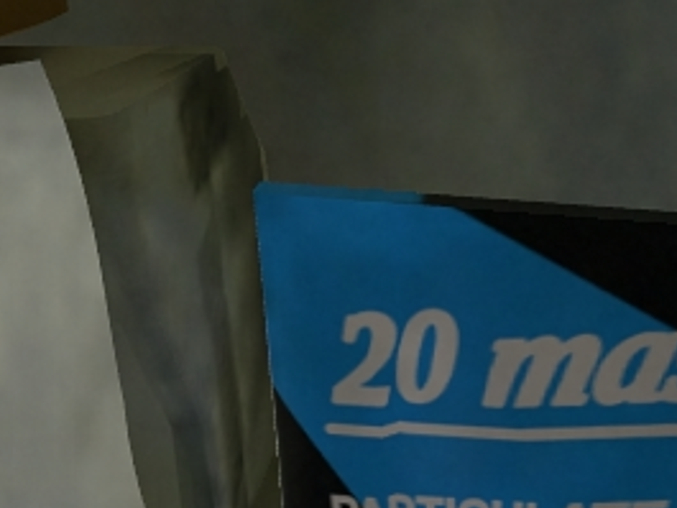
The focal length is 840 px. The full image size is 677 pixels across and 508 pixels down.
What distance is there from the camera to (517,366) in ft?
0.485

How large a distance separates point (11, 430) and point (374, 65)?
0.223m

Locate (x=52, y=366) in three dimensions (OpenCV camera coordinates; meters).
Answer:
(-0.055, 0.022, 0.167)

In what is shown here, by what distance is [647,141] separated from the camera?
328 millimetres

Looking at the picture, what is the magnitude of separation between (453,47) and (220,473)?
0.630 ft

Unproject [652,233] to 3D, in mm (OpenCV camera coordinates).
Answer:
(52, -3, 135)

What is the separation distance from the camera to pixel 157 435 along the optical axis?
22.3cm

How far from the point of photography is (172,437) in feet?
0.729

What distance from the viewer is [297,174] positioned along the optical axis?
377mm

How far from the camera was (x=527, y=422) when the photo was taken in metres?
0.152

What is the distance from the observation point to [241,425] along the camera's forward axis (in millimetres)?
253

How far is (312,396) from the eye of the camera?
0.157m

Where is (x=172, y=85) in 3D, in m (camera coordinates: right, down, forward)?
(-0.037, -0.037, 0.199)

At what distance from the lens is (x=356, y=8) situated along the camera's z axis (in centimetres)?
34.2

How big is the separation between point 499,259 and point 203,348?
10.3 cm
